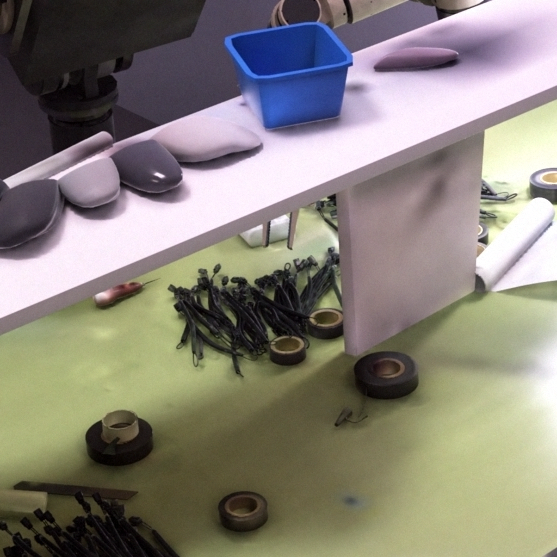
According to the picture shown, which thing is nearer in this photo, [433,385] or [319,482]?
[319,482]

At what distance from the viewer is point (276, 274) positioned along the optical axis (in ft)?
9.102

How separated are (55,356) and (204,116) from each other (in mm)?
460

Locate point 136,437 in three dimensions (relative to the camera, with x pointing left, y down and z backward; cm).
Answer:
(17.2, 19.1, -242.8)

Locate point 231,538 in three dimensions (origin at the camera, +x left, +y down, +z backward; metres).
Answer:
(0.053, 0.294, -2.277)

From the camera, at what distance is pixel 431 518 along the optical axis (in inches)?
90.16

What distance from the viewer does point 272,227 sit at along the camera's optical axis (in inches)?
112.54

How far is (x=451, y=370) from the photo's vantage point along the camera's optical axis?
8.393ft

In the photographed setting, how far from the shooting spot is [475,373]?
254.8cm

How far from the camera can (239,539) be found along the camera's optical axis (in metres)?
2.274

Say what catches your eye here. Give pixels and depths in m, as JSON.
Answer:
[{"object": "blue bin", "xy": [307, 74], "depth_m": 2.328}]

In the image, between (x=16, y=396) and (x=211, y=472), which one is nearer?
(x=211, y=472)

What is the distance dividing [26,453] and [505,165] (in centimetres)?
96.6

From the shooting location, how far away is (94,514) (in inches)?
91.69

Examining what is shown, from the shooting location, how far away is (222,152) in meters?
2.288

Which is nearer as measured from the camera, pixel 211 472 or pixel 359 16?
pixel 211 472

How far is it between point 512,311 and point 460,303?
7.3cm

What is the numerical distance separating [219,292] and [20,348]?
10.90 inches
